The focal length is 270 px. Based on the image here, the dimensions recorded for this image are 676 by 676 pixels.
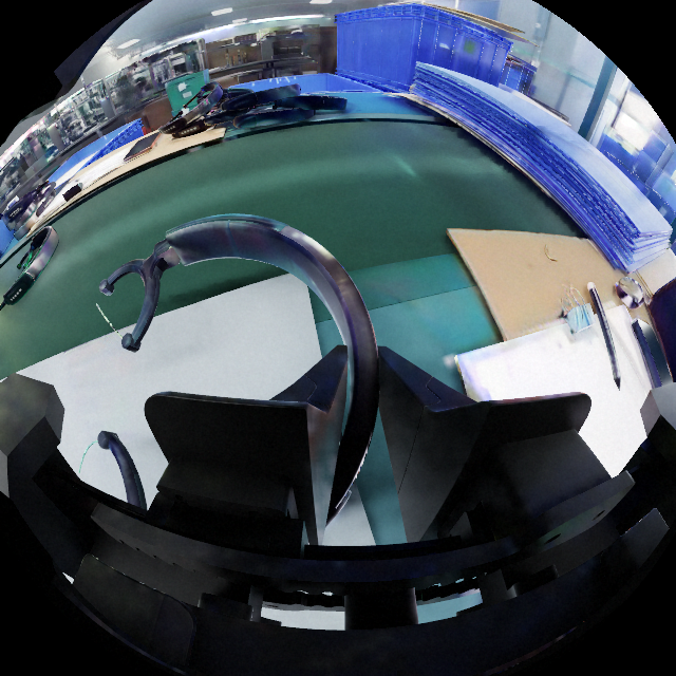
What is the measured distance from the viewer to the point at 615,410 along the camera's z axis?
13.5 centimetres

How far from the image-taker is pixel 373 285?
199 millimetres

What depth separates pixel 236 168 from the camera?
1.032 ft

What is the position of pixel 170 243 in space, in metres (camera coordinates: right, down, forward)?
(-0.100, -0.056, 0.132)

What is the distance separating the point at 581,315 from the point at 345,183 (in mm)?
289

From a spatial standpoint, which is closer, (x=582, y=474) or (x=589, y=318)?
(x=582, y=474)

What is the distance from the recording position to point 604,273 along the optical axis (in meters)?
0.22

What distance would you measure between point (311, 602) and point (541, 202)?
0.51 m

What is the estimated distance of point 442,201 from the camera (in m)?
0.27

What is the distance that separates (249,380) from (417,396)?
122mm

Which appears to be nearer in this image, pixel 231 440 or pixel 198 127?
pixel 231 440

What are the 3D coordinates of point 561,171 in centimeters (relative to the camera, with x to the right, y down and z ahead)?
(36.0, -26.8, 26.6)

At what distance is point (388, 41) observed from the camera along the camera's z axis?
530 millimetres

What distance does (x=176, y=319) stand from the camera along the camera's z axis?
0.18 meters

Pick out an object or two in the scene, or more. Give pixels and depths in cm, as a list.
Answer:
- black headband [351,310]: 10.5 cm

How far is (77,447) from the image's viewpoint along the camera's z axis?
12.6 centimetres

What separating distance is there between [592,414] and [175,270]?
0.38 metres

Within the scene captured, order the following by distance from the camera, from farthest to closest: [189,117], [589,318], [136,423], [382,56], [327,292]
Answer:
1. [382,56]
2. [189,117]
3. [589,318]
4. [136,423]
5. [327,292]
